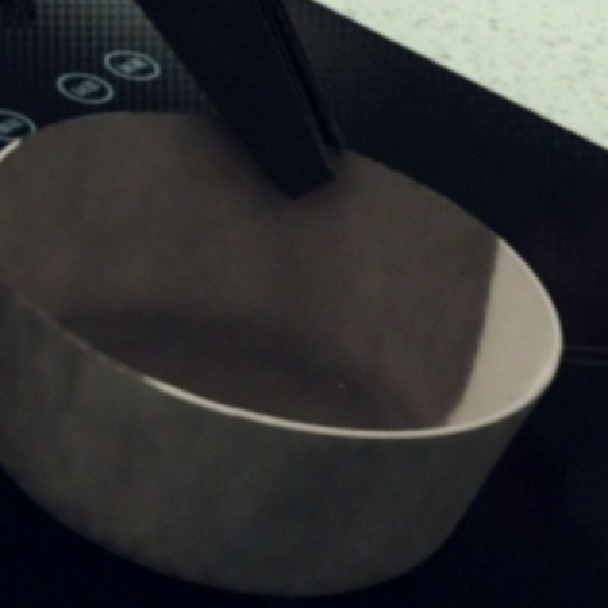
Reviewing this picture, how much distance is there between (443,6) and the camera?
3.434 feet

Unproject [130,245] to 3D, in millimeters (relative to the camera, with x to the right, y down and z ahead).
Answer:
(-36, -12, 840)

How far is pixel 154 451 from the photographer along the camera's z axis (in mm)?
750

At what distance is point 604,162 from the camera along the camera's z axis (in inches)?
38.76

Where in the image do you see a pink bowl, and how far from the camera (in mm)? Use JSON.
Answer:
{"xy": [346, 364], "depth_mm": 847}

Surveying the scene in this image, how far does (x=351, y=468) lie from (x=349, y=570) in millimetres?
30

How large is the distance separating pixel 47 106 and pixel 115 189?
11.9cm

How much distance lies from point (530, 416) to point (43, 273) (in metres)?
0.117

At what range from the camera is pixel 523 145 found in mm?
983

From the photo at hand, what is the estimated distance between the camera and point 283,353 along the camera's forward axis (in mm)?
851

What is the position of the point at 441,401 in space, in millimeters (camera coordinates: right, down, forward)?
(28, 20, 831)

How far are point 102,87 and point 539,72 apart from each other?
0.411 feet

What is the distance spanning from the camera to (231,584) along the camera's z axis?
2.521ft

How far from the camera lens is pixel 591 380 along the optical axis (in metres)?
0.897

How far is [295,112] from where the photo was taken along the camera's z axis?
0.825 metres
